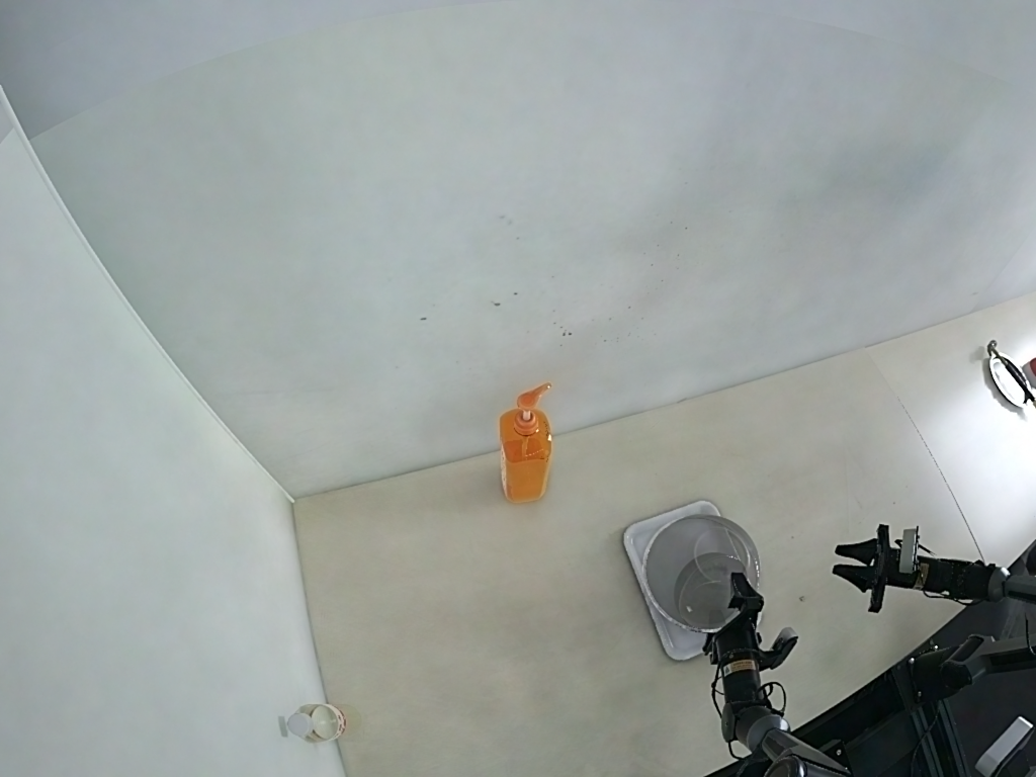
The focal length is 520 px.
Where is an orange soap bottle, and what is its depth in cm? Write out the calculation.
Location: (526, 466)
Opposite edges: (500, 455), (551, 454)
Apparent span = sqrt((551 - 500)^2 + (455 - 454)^2) = 51 px
True span: about 8.2 cm
Distance from the camera = focal length * true span / apparent span = 520 * 8.2 / 51 = 83.6 cm
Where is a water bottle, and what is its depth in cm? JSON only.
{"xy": [319, 729], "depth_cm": 54.4}
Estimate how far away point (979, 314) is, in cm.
126.5
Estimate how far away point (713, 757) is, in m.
0.672
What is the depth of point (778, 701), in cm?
71.7
